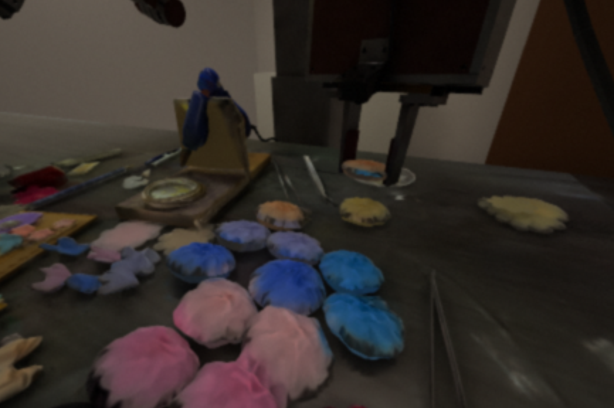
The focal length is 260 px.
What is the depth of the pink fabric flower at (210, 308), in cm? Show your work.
True span ≈ 4.2 cm
Endpoints: (185, 294), (245, 328)
Span in pixels = sqrt((245 - 185)^2 + (328 - 294)^2) = 69 px
Depth = focal length * true span / span in pixels = 260 * 4.2 / 69 = 15.8 cm
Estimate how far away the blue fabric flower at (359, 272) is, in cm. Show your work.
True span ≈ 4.3 cm
Endpoints: (321, 272), (381, 272)
Span in pixels = 381 - 321 = 60 px
Depth = focal length * true span / span in pixels = 260 * 4.3 / 60 = 18.6 cm
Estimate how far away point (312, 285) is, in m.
0.18
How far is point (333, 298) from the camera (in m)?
0.17
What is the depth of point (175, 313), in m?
0.15
